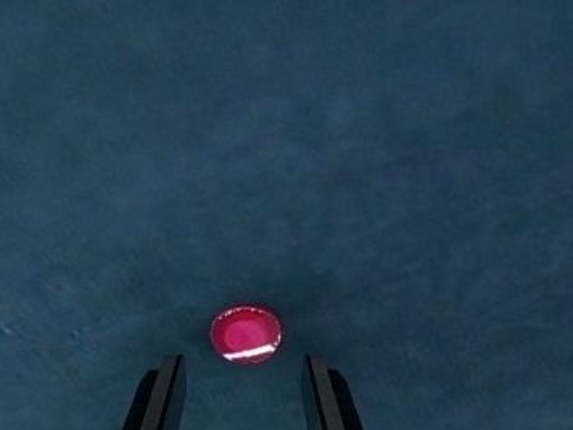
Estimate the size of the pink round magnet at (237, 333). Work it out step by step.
True size ≈ 2.9 cm
Edge pixels: (211, 333), (279, 333)
Size in the image = 279 - 211 = 68 px
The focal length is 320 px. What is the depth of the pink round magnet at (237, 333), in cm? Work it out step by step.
Distance from the camera = focal length * true size / size in the image = 320 * 2.9 / 68 = 13.6 cm
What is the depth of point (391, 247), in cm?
12.6
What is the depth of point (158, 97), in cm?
10.4
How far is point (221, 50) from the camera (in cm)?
9.9
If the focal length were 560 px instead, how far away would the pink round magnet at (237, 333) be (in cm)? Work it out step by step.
Distance from the camera = focal length * true size / size in the image = 560 * 2.9 / 68 = 23.9 cm
